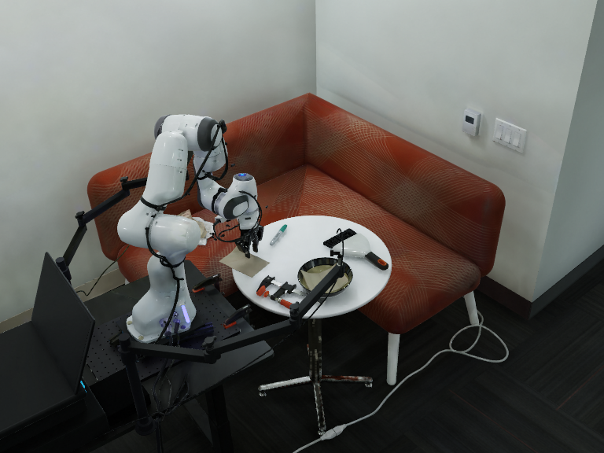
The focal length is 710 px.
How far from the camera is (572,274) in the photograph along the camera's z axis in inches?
143.38

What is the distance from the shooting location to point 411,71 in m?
3.444

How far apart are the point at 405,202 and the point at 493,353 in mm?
811

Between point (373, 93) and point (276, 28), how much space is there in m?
0.605

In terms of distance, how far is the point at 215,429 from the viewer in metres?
2.699

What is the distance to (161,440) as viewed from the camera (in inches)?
80.13

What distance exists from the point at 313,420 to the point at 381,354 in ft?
1.631

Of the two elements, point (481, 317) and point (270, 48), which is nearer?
point (481, 317)

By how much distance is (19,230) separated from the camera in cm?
324.3

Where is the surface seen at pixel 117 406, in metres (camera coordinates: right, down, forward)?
(-0.520, 0.507, 2.005)

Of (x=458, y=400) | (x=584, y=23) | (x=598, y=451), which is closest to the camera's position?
(x=584, y=23)

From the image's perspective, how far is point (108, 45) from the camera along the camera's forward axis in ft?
10.277

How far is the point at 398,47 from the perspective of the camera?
11.327 feet

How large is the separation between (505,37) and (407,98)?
682 millimetres

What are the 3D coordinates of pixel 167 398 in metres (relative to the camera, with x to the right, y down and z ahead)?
(-0.396, 0.505, 2.089)

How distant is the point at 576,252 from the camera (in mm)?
3553

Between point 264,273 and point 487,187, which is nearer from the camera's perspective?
point 264,273
